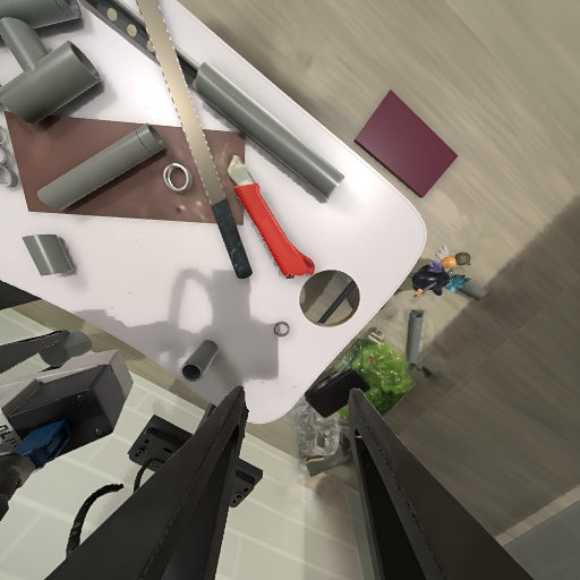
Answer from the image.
pointing at the grey tee fitting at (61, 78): required horizontal and vertical move
Use meters. Format: JSON Count right and up as positive.
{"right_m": -0.213, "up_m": 0.175}
does the red utility knife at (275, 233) fall within 0.07 meters of gripper tips
Format: JSON
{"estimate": false}
How far ahead of the fingertips, along the approach axis, is the long grey pipe at (252, 117)? Use meters. Format: JSON
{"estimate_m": 0.171}
Quick sanity check: is the point at (199, 139) closer than 0.1 meters to the end effector tips? Format: JSON
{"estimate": false}
